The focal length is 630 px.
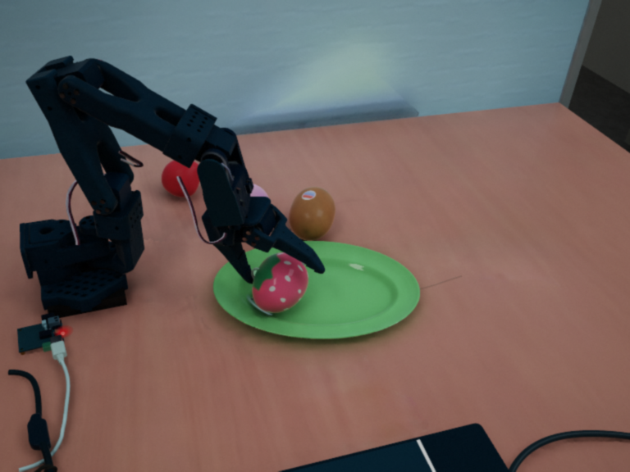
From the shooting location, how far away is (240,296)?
696 millimetres

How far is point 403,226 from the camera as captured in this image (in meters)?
0.83

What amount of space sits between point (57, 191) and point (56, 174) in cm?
4.6

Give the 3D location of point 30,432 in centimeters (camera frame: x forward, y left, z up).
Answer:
(54.0, 24.2, -16.7)

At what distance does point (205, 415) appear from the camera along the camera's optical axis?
0.58m

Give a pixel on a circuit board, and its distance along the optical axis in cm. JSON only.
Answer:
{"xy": [48, 329], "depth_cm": 64.3}

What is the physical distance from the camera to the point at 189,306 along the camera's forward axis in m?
0.69

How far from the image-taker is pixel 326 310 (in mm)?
691

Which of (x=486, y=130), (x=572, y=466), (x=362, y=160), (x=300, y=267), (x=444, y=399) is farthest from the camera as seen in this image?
(x=486, y=130)

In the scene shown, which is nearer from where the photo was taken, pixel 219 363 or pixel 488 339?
pixel 219 363

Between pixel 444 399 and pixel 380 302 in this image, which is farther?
pixel 380 302

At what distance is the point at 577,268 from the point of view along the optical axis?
2.552 feet

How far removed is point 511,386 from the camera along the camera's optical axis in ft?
2.04

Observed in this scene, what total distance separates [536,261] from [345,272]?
0.24m

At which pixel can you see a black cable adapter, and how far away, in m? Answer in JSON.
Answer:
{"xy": [35, 428], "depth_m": 0.543}

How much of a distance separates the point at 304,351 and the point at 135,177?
400 millimetres

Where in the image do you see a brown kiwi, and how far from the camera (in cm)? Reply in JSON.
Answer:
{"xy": [313, 215], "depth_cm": 75.8}

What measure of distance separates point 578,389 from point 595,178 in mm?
441

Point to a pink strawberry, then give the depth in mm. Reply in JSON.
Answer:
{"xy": [286, 285], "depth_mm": 651}

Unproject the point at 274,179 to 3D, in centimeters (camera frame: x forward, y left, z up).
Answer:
(90.7, 5.8, 8.0)

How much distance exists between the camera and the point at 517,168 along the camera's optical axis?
3.178 ft
